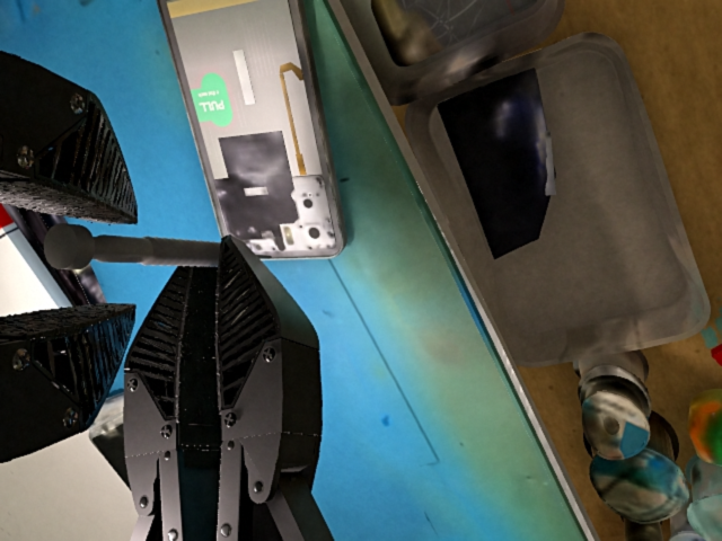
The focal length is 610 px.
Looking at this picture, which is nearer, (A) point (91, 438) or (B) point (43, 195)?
(B) point (43, 195)

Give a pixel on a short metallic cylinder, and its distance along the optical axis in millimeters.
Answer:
[606,411], 351 millimeters

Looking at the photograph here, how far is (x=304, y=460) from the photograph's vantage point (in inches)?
8.01

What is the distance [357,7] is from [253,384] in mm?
229

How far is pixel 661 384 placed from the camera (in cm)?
39.0

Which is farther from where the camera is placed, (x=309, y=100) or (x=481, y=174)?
(x=481, y=174)

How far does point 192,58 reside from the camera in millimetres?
287

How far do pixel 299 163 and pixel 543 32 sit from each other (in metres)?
0.133

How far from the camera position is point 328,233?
30.4 centimetres

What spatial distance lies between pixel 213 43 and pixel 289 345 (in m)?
0.157

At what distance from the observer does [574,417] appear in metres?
0.421

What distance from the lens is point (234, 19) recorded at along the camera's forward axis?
0.895 ft

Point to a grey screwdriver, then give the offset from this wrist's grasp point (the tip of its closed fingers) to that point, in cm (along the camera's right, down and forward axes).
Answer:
[60,238], offset (-0.7, -0.7, -2.6)

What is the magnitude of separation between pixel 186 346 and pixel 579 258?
248mm

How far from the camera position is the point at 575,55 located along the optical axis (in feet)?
1.062

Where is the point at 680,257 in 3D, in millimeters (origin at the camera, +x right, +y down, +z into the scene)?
(178, -7, 340)

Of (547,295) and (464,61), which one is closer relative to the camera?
(464,61)

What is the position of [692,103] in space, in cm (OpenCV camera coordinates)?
(17.2, -8.7, 31.8)

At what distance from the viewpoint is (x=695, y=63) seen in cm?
31.0
